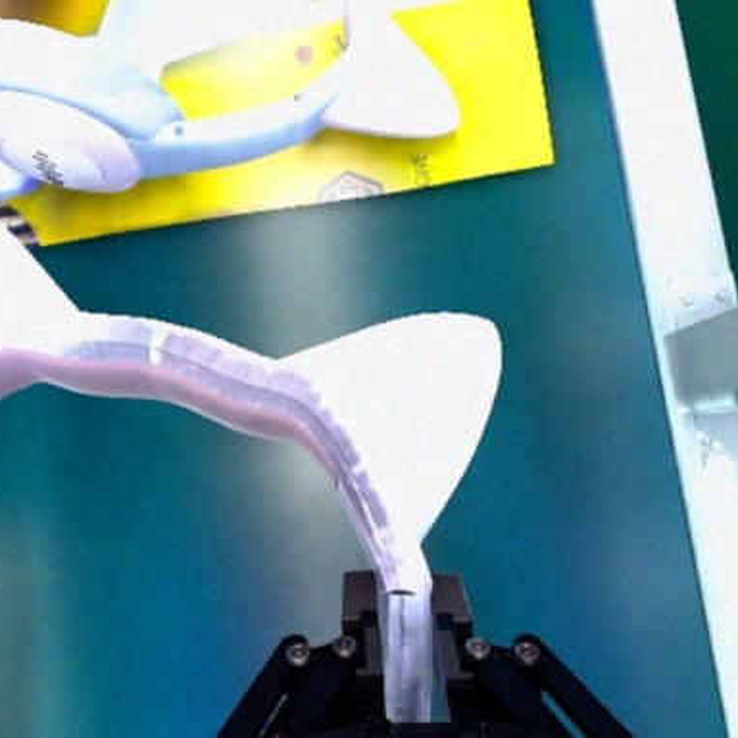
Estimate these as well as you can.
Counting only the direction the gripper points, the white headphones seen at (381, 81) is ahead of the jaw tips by 18 centimetres.
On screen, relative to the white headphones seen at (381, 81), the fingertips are lower.
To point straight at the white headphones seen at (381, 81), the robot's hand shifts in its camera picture up.
